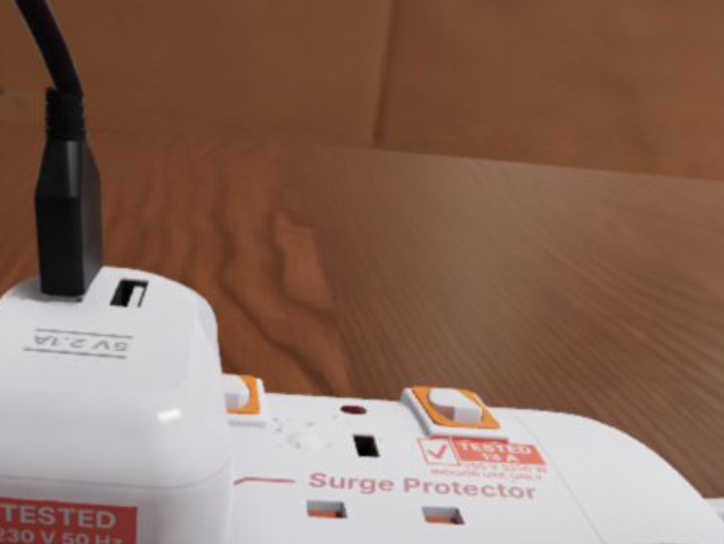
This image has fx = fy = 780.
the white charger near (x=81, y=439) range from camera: 10.8 cm
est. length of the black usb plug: 3.5 cm
